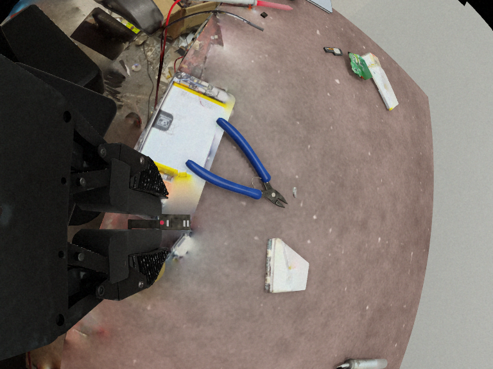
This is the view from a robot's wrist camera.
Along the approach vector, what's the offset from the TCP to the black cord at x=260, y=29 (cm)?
7.9 centimetres
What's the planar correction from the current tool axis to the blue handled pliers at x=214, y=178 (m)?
Right by 0.036 metres and up by 0.044 metres
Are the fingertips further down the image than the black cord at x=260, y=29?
Yes
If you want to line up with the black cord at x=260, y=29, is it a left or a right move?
Right
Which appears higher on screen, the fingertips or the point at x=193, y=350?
The fingertips
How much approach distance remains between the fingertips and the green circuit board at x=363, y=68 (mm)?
191 millimetres
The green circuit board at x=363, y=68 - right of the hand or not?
Yes
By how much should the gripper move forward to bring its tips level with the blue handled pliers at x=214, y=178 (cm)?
5.0 centimetres
